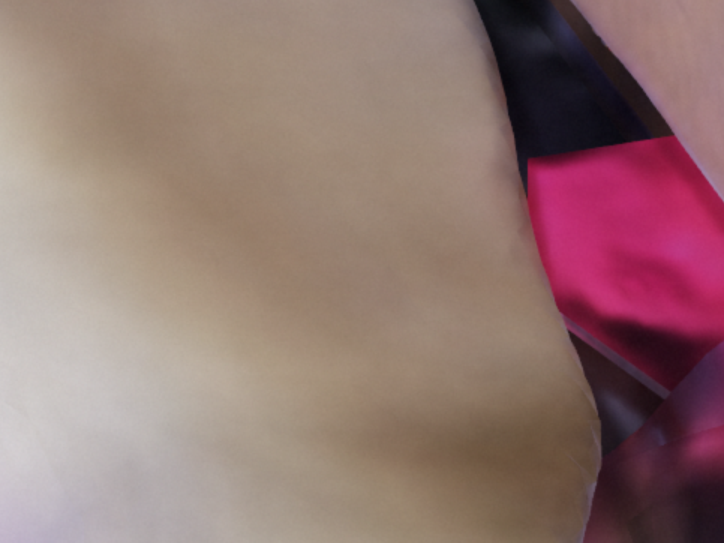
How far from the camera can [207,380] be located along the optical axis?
81.3 cm

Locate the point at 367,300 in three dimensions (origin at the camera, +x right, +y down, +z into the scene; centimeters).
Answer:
(0.1, 0.7, 86.2)

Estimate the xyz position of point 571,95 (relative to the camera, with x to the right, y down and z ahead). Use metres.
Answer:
(0.062, -0.052, 1.053)

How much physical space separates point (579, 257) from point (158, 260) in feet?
0.491

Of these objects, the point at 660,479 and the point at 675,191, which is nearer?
the point at 660,479

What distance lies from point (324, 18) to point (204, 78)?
6.6cm

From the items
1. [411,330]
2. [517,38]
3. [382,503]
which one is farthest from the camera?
[517,38]

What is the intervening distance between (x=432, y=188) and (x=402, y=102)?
35 millimetres

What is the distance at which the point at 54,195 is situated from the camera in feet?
2.753

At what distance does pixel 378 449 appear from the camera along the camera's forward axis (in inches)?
31.76

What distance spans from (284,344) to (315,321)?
1.5 centimetres

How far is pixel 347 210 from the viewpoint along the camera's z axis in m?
0.887

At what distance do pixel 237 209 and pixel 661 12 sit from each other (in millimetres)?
121

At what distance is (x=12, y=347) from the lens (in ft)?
2.653

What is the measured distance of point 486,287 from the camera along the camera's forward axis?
2.925 ft

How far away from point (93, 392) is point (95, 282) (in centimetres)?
3.1

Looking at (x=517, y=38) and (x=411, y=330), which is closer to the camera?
(x=411, y=330)

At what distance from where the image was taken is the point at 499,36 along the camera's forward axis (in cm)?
107.2

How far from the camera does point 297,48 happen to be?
37.16 inches

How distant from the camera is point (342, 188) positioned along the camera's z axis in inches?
35.19

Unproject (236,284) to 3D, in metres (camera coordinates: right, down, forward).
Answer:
(-0.030, 0.003, 0.844)

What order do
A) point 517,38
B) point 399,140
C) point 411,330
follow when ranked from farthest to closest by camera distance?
point 517,38
point 399,140
point 411,330

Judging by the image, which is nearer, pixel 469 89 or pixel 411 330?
pixel 411 330
